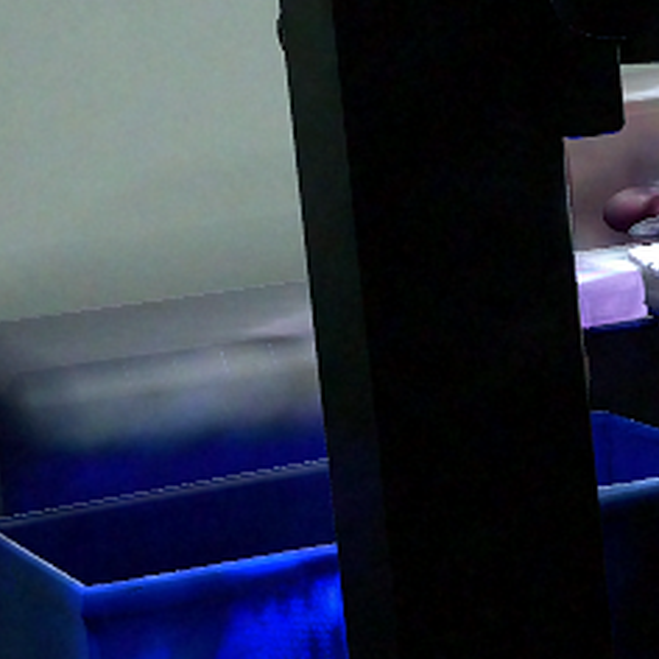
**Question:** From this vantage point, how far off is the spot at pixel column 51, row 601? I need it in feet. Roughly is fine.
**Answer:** around 13 feet

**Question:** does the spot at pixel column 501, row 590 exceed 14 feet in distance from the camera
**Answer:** no

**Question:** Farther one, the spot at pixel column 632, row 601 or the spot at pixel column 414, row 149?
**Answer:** the spot at pixel column 632, row 601

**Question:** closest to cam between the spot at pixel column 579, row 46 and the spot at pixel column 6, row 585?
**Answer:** the spot at pixel column 579, row 46

